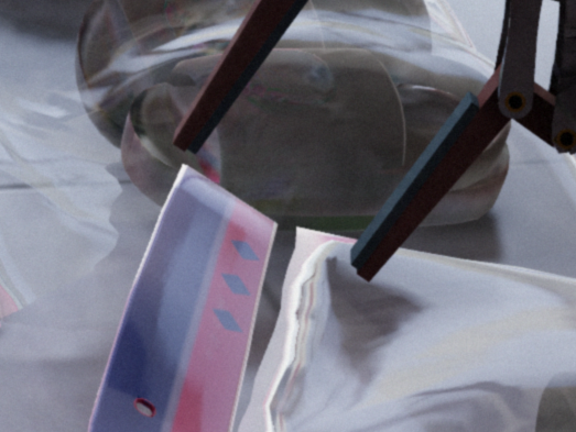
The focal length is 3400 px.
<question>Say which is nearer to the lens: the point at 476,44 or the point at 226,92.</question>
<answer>The point at 226,92.</answer>
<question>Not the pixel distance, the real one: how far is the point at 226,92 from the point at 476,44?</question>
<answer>494 millimetres.</answer>
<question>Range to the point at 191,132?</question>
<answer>977 millimetres.</answer>
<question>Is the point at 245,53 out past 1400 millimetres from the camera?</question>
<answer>No.</answer>
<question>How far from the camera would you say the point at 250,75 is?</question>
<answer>974 millimetres.</answer>
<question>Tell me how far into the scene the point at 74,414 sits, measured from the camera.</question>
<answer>1051 millimetres.</answer>
